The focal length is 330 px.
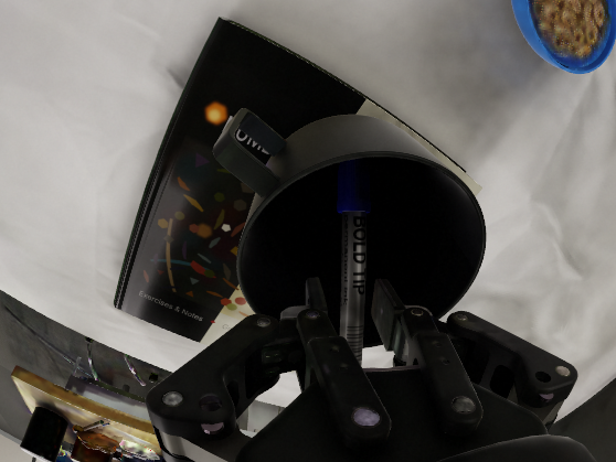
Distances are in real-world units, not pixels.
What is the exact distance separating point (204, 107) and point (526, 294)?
388mm

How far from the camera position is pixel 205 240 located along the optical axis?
244 millimetres

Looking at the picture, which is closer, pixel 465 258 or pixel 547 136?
pixel 465 258

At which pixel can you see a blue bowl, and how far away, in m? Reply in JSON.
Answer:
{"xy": [558, 6], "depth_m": 0.137}

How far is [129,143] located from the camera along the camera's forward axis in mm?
221

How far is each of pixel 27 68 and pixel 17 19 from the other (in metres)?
0.045

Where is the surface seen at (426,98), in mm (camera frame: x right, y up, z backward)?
(86, 94, -213)

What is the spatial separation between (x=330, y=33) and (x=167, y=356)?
16.04 inches

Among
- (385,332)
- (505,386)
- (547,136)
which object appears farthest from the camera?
(547,136)

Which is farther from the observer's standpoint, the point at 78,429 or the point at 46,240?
the point at 78,429

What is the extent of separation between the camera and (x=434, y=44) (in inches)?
7.48

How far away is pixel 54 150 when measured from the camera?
8.50 inches

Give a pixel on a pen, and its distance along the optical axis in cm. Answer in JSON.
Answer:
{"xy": [356, 207], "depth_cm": 17.8}

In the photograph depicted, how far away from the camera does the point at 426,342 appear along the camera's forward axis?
0.095m

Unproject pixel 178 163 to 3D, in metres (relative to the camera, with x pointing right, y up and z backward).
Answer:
(-0.086, 0.046, -0.206)

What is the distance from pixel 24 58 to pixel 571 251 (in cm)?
55.9

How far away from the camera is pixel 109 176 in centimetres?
23.6

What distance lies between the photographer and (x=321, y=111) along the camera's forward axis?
0.191m

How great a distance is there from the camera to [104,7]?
15.9 cm
